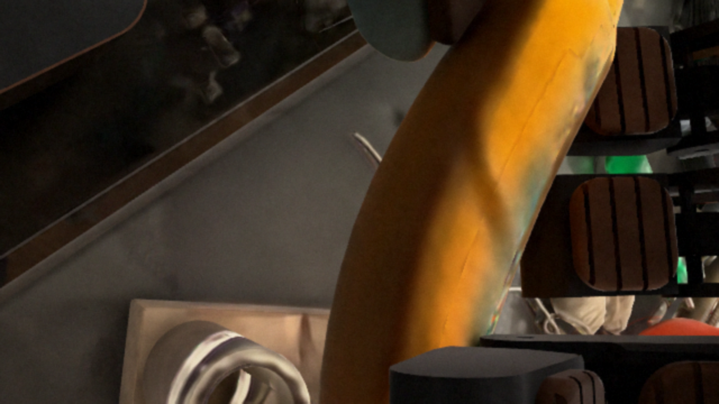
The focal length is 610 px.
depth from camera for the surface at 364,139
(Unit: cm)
25 cm
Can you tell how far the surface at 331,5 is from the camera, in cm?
110 cm
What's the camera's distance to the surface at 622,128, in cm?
10 cm
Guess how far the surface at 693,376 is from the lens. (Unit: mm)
61 mm
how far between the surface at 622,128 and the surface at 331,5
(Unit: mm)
1062 mm
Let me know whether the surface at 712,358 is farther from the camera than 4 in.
no
